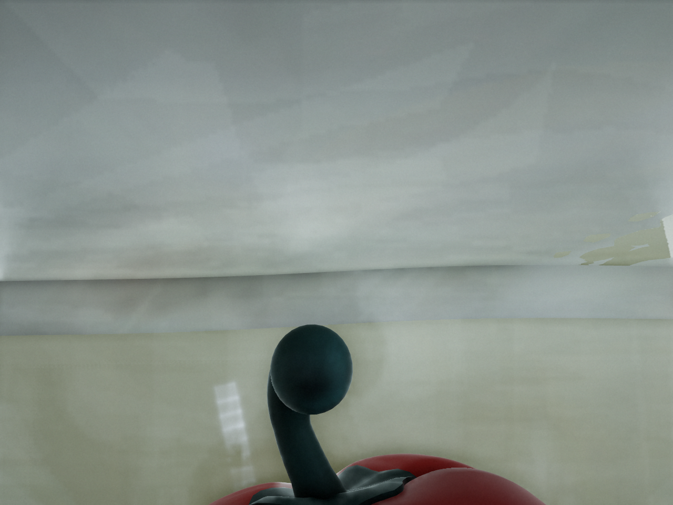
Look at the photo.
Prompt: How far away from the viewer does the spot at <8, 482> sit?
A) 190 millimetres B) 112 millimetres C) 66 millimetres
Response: B) 112 millimetres

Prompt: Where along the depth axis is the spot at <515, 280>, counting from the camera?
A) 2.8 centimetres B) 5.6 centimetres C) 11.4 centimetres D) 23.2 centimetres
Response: C) 11.4 centimetres

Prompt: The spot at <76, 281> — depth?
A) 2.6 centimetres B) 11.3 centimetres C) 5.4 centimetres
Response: B) 11.3 centimetres

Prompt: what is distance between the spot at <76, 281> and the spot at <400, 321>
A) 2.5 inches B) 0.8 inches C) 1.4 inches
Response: A) 2.5 inches

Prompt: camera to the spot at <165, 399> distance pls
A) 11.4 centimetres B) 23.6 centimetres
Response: A) 11.4 centimetres

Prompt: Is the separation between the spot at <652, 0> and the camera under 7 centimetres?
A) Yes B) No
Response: A) Yes

